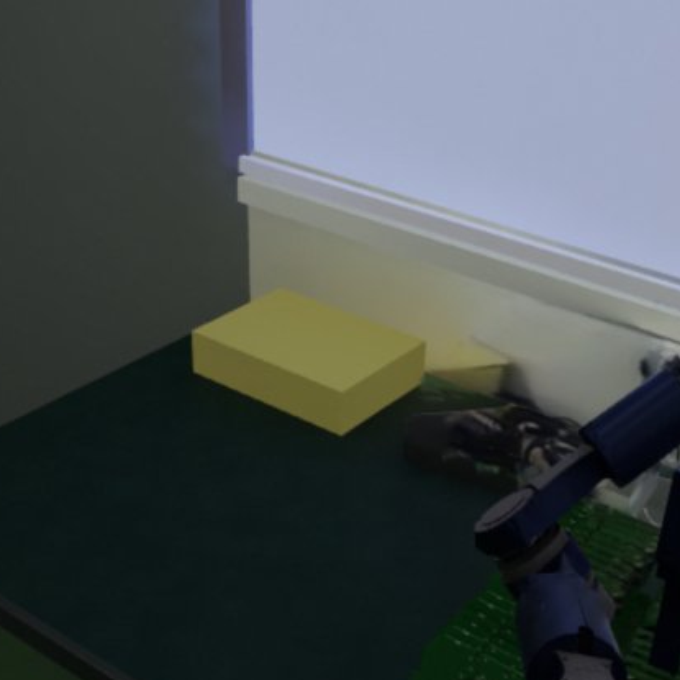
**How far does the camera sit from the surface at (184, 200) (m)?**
2.37 m

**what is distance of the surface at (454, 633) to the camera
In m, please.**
1.25 m

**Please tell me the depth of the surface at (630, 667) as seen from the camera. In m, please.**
1.20 m

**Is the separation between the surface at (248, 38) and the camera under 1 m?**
no

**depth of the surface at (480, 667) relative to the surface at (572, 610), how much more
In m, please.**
0.35 m

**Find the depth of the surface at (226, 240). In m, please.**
2.33 m

